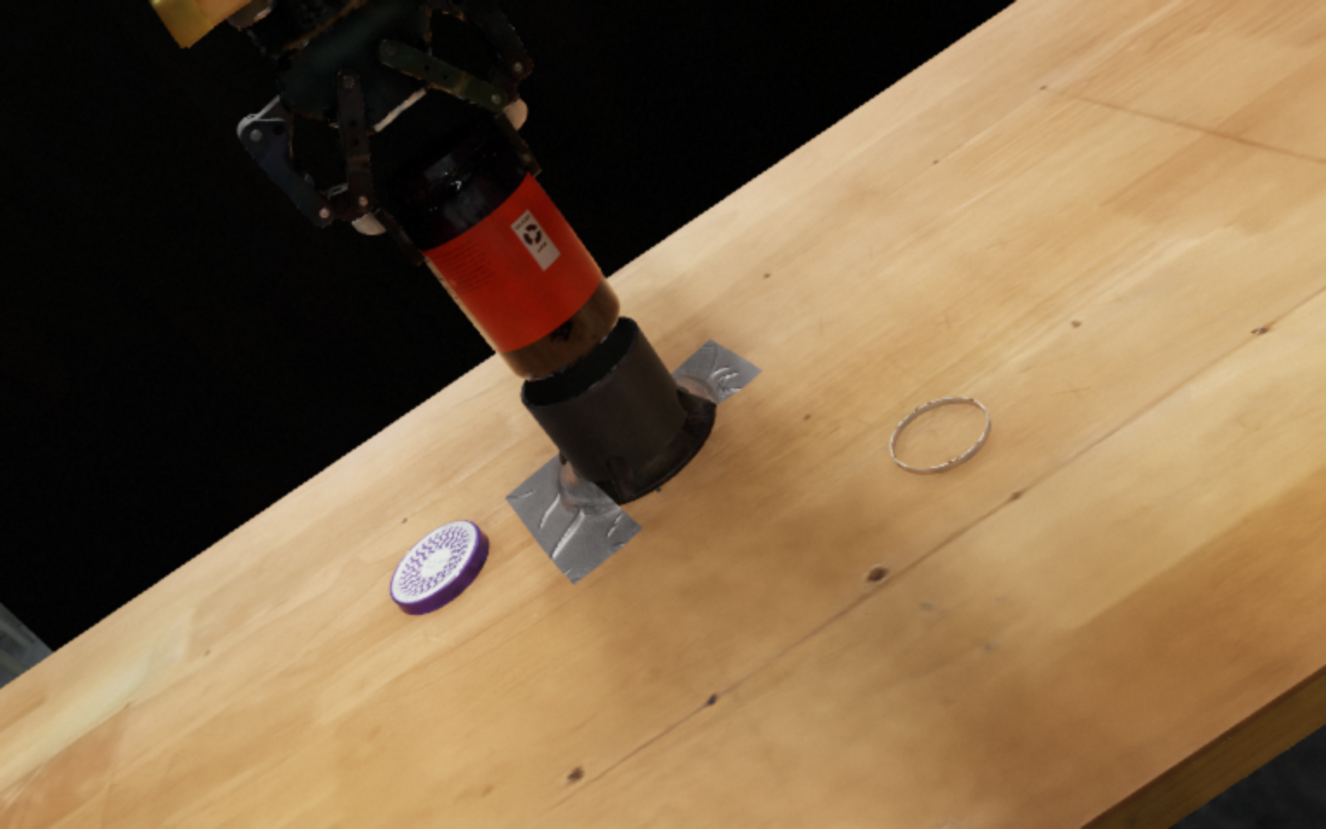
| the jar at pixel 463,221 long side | 14.2 centimetres |
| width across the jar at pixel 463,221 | 7.2 centimetres |
